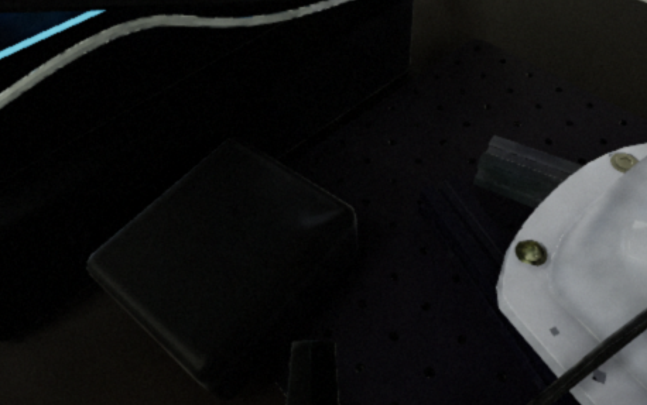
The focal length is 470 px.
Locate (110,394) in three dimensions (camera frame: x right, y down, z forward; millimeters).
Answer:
(-120, 108, 266)

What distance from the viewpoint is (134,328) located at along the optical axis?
288 millimetres

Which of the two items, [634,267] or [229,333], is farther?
[229,333]

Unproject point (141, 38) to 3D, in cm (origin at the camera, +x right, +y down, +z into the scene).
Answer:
(-10.4, -9.4, 26.3)

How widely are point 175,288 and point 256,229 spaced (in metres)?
0.049

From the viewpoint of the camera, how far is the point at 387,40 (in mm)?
355

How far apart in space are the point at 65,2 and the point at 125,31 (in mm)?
23

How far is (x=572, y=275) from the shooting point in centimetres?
19.5

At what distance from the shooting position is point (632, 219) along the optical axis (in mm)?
168

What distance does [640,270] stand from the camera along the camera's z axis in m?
0.160

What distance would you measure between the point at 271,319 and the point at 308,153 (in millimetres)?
148

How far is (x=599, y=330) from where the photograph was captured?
0.196 m

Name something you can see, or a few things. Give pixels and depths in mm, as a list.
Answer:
- small black box (171, 270): 236 mm

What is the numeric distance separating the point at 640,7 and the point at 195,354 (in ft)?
1.565

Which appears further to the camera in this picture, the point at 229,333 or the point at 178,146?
the point at 178,146

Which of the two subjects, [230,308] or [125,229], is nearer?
[230,308]

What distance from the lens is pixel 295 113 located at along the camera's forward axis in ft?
1.102

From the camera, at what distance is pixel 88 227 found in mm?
275
